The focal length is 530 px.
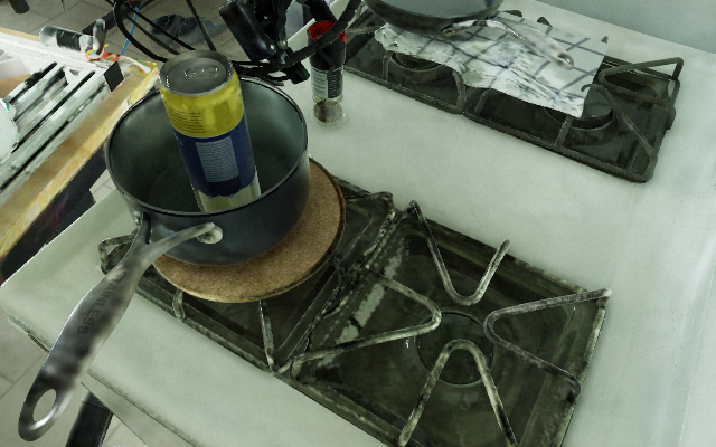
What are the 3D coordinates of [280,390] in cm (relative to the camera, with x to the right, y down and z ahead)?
(-6.5, 14.0, 44.0)

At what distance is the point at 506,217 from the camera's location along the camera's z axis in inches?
21.85

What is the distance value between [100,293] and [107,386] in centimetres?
18.7

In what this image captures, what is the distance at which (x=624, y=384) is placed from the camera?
0.445m

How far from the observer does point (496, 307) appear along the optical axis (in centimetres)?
51.5

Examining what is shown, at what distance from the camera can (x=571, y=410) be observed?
16.87 inches

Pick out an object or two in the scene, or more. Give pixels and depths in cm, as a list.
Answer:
- frying pan (527, 36): 55.9 cm
- dark grey saucepan (152, 144): 49.4 cm
- grate (407, 430): 39.1 cm

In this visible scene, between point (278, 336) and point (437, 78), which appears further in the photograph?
point (437, 78)

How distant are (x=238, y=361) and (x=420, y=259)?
20.8cm

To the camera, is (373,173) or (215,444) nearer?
(215,444)

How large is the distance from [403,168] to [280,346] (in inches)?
9.71

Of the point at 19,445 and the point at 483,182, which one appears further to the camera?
the point at 19,445

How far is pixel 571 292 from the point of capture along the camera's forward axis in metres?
0.502

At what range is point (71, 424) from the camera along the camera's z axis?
129.1 cm

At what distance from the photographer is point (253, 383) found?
0.443m

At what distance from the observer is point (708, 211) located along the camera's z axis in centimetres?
54.2

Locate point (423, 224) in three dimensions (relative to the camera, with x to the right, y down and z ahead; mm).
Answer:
(62, 1, 501)

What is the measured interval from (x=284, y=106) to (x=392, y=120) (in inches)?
7.83
